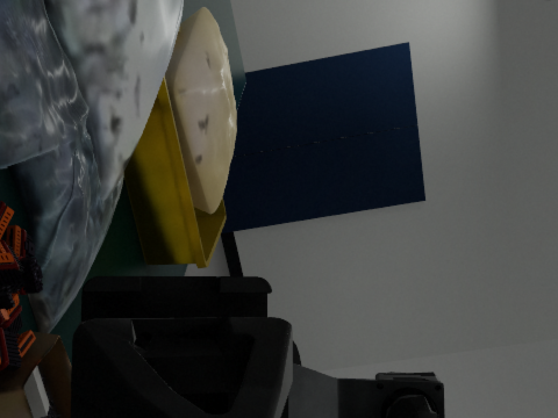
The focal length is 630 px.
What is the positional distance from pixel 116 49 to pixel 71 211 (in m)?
0.222

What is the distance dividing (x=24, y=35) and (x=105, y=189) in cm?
23.0

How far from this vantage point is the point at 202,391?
7.26 inches

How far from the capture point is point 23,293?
57.5 centimetres

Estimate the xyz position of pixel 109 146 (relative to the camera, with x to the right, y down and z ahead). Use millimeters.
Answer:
(-209, -77, 774)

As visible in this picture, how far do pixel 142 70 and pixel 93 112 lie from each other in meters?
0.109

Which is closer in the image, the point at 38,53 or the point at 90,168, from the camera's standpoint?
the point at 38,53

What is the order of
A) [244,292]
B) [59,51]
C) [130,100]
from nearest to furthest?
[244,292] < [59,51] < [130,100]

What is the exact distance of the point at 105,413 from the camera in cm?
19.0

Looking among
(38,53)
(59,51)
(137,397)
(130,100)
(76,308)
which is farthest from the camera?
(130,100)

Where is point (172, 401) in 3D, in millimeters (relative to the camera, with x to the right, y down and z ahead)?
(-25, 45, 147)

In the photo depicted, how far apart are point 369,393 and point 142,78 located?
66.9 cm

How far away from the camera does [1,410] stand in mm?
495

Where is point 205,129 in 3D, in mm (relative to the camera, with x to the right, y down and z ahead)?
(-117, -126, 1000)

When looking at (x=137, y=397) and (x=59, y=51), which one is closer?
(x=137, y=397)

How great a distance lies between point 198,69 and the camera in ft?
3.243

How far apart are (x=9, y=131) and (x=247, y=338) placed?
0.461m

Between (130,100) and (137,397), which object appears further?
(130,100)

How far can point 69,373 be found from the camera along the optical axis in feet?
1.980

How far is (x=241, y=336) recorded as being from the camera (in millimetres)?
189

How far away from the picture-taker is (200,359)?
7.29 inches

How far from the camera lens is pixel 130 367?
0.533ft

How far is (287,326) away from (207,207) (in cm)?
87.0
